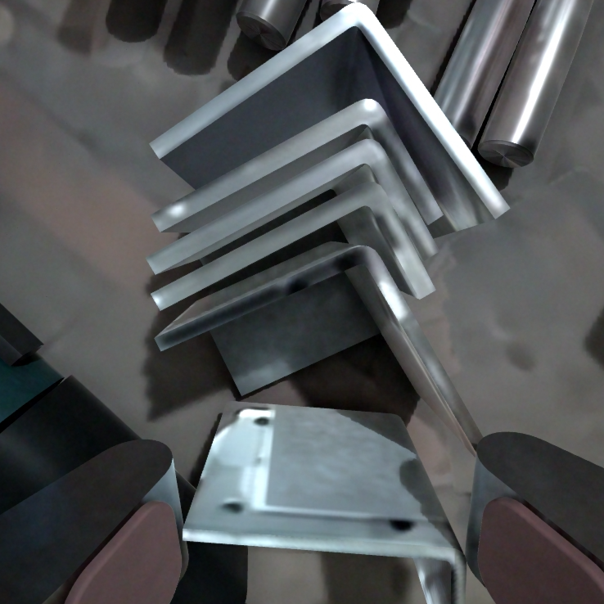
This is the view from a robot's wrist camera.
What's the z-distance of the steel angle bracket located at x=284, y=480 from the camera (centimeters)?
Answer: 13.0 cm.
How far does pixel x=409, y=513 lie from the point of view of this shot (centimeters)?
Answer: I'd estimate 12.1 cm.
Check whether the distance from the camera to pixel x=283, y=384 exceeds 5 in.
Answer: yes
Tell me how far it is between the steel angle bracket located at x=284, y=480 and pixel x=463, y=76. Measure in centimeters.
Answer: It's about 15.8 cm.
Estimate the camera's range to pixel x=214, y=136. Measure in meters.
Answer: It's 0.126 m away.
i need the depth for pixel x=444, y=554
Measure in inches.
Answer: 4.4 in or so.
